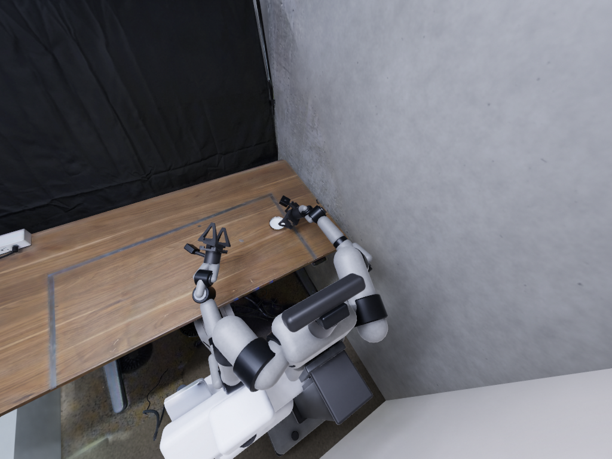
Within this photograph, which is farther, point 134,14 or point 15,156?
point 15,156

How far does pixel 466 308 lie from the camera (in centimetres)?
82.6

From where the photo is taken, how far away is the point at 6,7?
773 millimetres

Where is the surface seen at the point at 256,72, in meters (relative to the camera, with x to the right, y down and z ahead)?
(-0.263, -0.839, 1.339)

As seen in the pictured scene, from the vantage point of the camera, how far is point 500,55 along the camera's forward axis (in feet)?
1.72

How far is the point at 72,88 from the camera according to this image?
1010 millimetres

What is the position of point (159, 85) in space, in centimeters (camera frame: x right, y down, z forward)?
(-67.2, -65.9, 115.2)

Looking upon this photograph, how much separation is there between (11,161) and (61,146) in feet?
0.57

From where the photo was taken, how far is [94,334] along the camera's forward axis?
0.94 meters

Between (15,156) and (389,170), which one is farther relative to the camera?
(15,156)

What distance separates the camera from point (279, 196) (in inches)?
57.19

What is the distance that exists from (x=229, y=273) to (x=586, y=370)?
115.3 cm

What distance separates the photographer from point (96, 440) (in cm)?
140.8

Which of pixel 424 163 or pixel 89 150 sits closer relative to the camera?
pixel 424 163

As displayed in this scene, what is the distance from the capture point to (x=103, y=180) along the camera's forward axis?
49.80 inches

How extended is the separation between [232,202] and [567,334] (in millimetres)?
1361

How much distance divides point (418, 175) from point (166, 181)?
4.312ft
